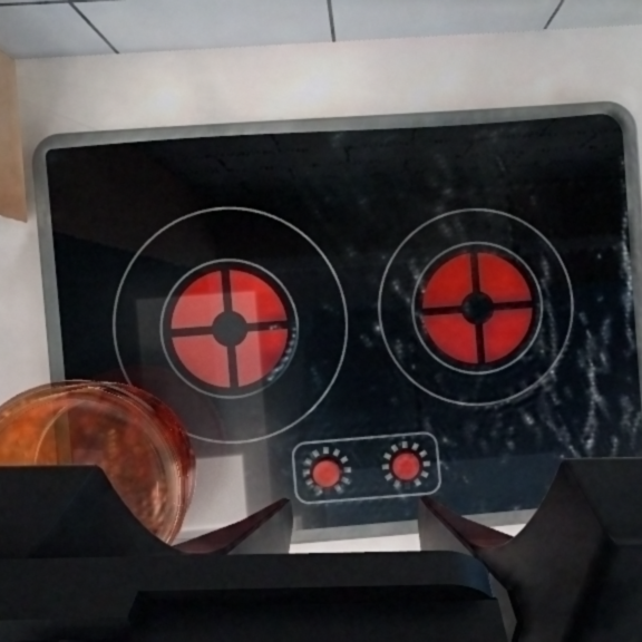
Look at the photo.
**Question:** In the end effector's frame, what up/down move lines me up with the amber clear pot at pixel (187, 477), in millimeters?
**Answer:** 19 down

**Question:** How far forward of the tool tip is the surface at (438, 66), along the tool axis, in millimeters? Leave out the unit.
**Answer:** 147

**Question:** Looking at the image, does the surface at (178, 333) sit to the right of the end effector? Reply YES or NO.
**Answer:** NO

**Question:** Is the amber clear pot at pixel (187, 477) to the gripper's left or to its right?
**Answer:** left

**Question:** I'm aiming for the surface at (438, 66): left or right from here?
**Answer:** right

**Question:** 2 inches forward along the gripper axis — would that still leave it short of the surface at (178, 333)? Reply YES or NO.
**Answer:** YES

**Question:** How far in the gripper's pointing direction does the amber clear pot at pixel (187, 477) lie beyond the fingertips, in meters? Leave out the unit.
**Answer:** 0.032

